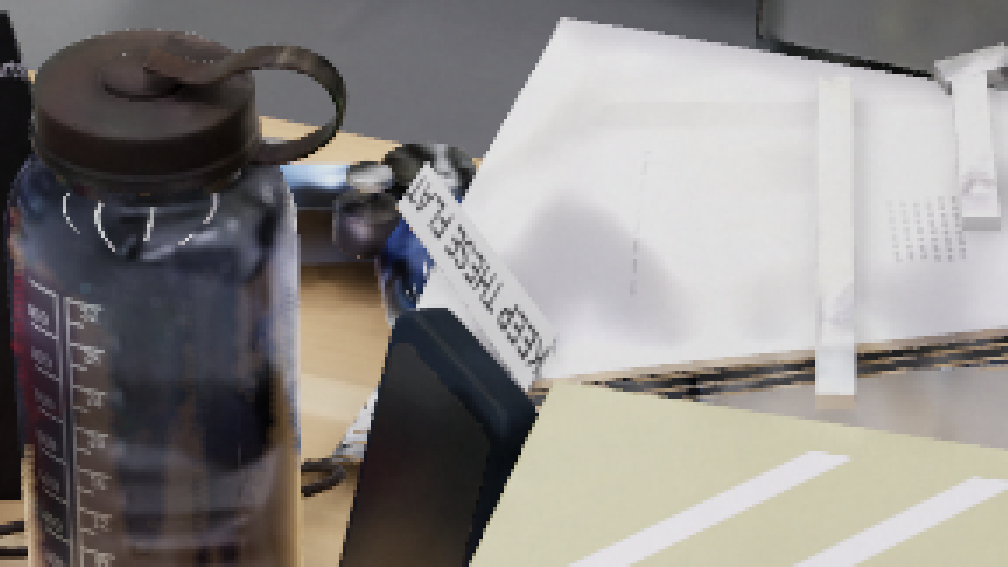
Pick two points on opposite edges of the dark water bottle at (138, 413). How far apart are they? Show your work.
Actual size ≈ 9.0 cm
Edges: (18, 417), (300, 409)
Apparent size = √((300 - 18)² + (417 - 409)²) = 282 px
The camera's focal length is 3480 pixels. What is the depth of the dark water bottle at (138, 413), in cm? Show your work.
Depth = focal length · actual size / apparent size = 3480 · 9.0 / 282 = 111.1 cm
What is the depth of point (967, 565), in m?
0.95
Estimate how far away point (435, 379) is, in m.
1.03
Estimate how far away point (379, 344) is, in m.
1.32
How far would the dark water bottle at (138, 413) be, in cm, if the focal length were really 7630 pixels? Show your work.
Depth = focal length · actual size / apparent size = 7630 · 9.0 / 282 = 243.5 cm
